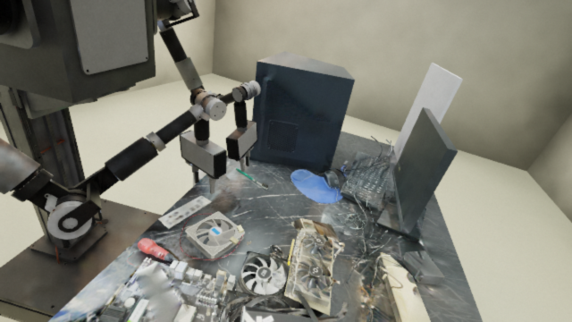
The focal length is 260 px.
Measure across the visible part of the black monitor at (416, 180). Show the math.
Actual size ~ 39.2 cm
Opposite edges: (394, 232), (440, 125)
Size in the image = sqrt((440 - 394)**2 + (232 - 125)**2) = 116 px
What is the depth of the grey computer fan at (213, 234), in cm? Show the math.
Actual size ~ 12.1 cm
Opposite edges: (197, 247), (231, 221)
Size in the image = sqrt((231 - 197)**2 + (247 - 221)**2) = 43 px
Depth = focal length * actual size / size in the image = 260 * 12.1 / 43 = 73.2 cm
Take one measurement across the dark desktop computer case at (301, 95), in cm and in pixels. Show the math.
Actual size ~ 48.7 cm
Opposite edges: (292, 166), (307, 57)
Size in the image = sqrt((307 - 292)**2 + (166 - 57)**2) = 110 px
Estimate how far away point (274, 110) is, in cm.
105.4
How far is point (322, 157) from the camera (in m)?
1.18
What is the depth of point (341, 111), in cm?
106.5
